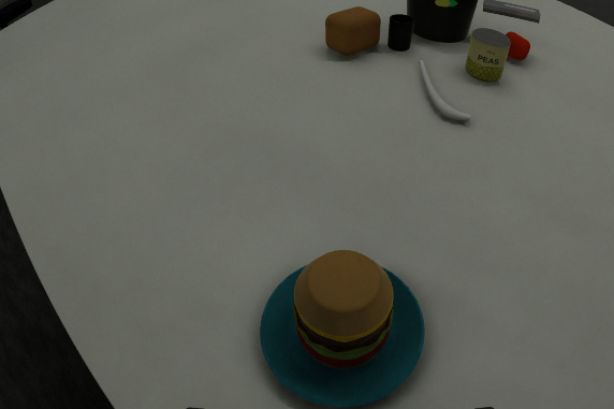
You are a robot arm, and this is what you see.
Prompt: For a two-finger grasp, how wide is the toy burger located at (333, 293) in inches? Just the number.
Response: 1.9

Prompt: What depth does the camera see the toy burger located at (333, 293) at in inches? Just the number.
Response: 7.4

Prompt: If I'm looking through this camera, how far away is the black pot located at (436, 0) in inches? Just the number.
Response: 16.3

